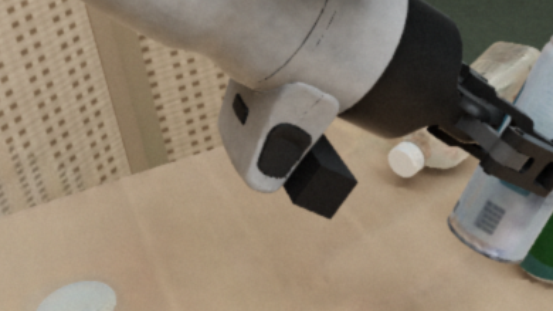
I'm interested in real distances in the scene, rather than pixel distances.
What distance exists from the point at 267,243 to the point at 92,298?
0.162m

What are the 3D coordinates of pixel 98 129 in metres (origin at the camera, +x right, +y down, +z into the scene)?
(-0.251, -0.036, 1.187)

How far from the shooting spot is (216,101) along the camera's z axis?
1287 mm

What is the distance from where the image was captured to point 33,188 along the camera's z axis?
1.112 meters

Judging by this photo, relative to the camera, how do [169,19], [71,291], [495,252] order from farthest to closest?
[71,291] > [495,252] > [169,19]

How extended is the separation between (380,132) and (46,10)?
73.2 centimetres

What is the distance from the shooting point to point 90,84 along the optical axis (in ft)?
3.799

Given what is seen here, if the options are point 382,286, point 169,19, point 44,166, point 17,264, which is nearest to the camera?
point 169,19

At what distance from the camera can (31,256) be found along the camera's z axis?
31.70 inches

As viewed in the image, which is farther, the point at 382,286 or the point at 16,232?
the point at 16,232

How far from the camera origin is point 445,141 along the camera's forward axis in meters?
0.472

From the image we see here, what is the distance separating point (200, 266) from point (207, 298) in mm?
47

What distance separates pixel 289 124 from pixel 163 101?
85.2cm

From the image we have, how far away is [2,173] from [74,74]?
167 millimetres

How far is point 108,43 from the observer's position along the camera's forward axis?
116.6 cm

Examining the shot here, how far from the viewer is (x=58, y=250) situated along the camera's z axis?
80.7cm

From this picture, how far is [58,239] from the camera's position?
82.3cm

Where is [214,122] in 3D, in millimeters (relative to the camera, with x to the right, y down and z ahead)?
(-95, -50, 1302)

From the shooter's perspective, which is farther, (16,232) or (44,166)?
(44,166)

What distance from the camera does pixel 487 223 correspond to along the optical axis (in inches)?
20.51

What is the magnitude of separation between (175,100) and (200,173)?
388 mm

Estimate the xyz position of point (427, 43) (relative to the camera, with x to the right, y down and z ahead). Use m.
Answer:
(0.074, -0.055, 0.424)
